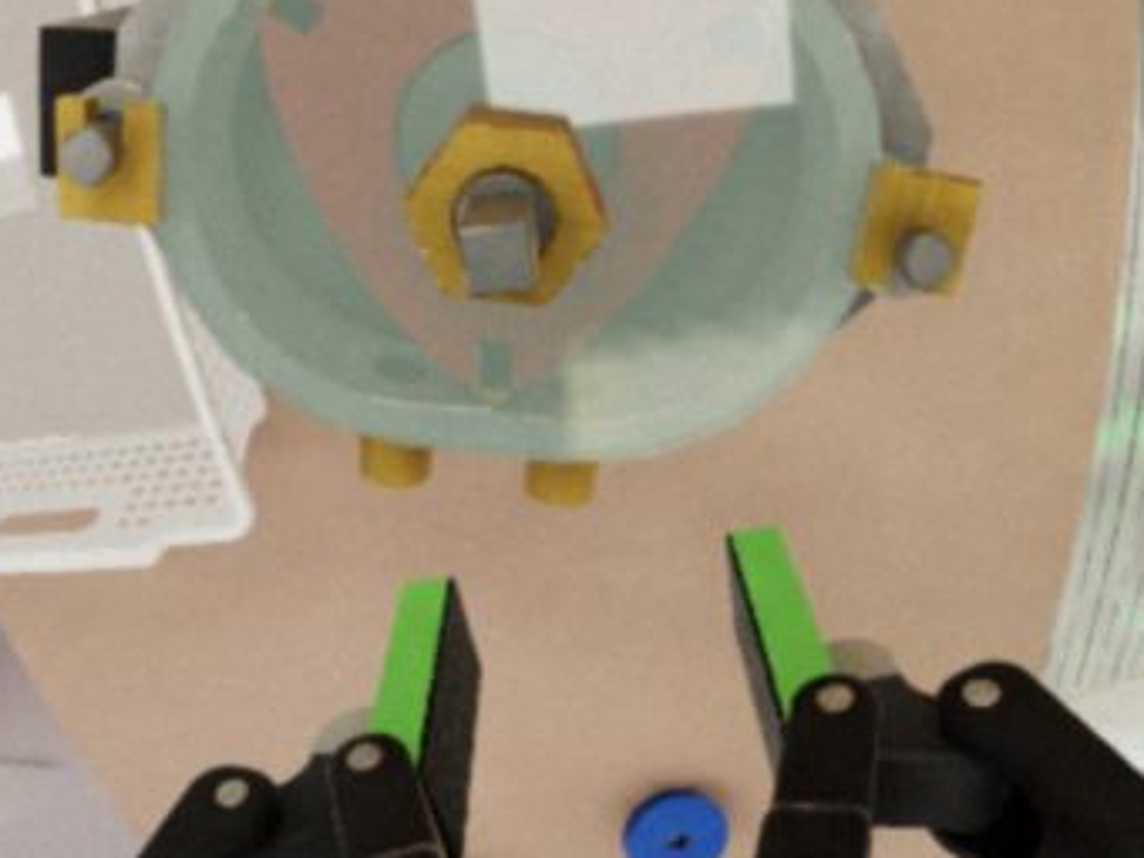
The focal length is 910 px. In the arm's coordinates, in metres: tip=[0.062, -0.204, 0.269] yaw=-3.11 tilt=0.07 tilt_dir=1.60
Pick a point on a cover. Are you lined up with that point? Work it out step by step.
Cover: pixel (317, 267)
Spot straight below the gripper: (572, 234)
Gap right in the picture: about -0.036 m
Gap up in the picture: about 0.064 m (measured parallel to the ground, though from here the point appears below the landing spot)
Picture right, in the arm's axes = (cos(yaw), sin(yaw)) = (cos(-3.11), sin(-3.11)) = (-1.000, -0.032)
Picture up, in the arm's axes = (-sin(yaw), cos(yaw)) = (0.032, -1.000)
Move = gap right * picture right + gap up * picture up = -0.036 * (-1.000, -0.032) + 0.064 * (0.032, -1.000) = (0.038, -0.063) m
Goal = tip + move = (0.062, -0.204) + (0.038, -0.063) = (0.100, -0.267) m
Distance to move = sqrt(0.038^2 + (-0.063)^2) = 0.074 m
Lined up (within 0.02 m)? 0.074 >= 0.02, so no
